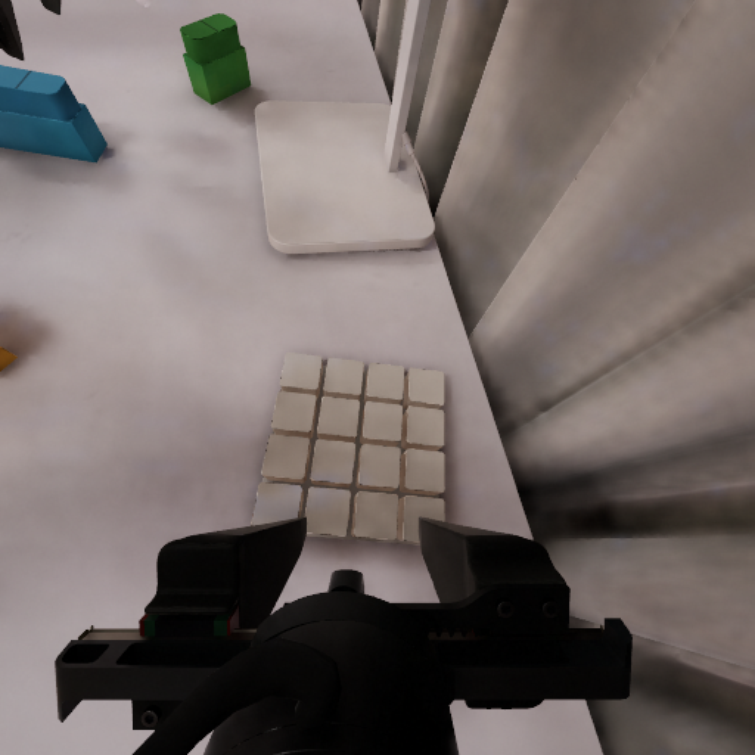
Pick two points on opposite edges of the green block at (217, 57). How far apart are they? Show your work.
Real size: about 6.7 cm
Edges: (185, 67), (244, 50)
Apparent size = sqrt((244 - 185)^2 + (67 - 50)^2) = 61 px
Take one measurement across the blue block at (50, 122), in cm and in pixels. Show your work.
Real size: about 7.4 cm
Edges: (45, 154), (58, 75)
Apparent size = sqrt((58 - 45)^2 + (154 - 75)^2) = 80 px
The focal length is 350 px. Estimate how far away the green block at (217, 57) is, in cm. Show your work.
Distance from the camera = focal length * real size / apparent size = 350 * 6.7 / 61 = 38.4 cm
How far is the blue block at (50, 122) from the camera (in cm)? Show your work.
Distance from the camera = focal length * real size / apparent size = 350 * 7.4 / 80 = 32.4 cm
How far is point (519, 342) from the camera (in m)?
0.343
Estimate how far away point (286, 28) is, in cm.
49.0
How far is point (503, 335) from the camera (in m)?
0.342
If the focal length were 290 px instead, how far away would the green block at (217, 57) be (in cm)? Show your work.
Distance from the camera = focal length * real size / apparent size = 290 * 6.7 / 61 = 31.9 cm
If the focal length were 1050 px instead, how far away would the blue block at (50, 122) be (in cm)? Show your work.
Distance from the camera = focal length * real size / apparent size = 1050 * 7.4 / 80 = 97.1 cm
